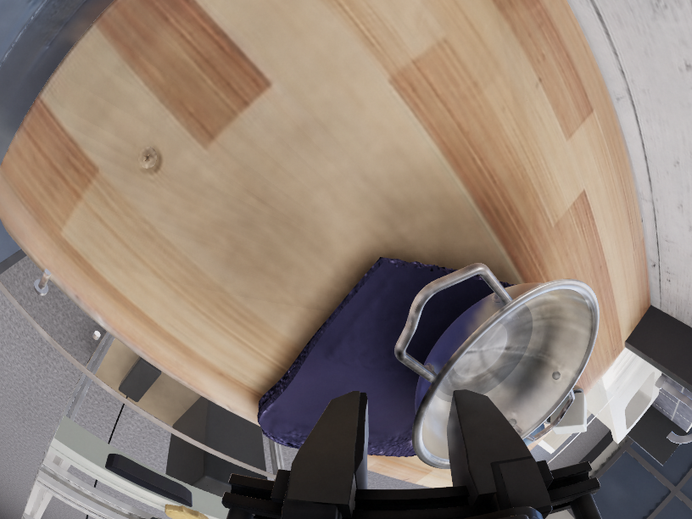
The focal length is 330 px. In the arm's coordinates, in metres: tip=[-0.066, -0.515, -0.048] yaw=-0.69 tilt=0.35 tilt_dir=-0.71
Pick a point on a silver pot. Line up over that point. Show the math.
Silver pot: pixel (505, 359)
Where the gripper would land: (384, 362)
Error right in the picture ≈ 0.065 m
Error up in the picture ≈ -0.019 m
Picture right, in the arm's axes = (cos(yaw), sin(yaw)) = (cos(-0.69), sin(-0.69)) = (0.771, -0.637)
Picture up, in the arm's axes = (-sin(yaw), cos(yaw)) = (0.637, 0.771)
Move = error right × picture right + error up × picture up = 0.065 × (0.771, -0.637) + (-0.019) × (0.637, 0.771) = (0.038, -0.056) m
Target = tip + move = (-0.066, -0.515) + (0.038, -0.056) = (-0.028, -0.571) m
Distance to move = √(0.038² + (-0.056)²) = 0.068 m
Lined up already (within 0.02 m)? 0.068 ≥ 0.02, so no
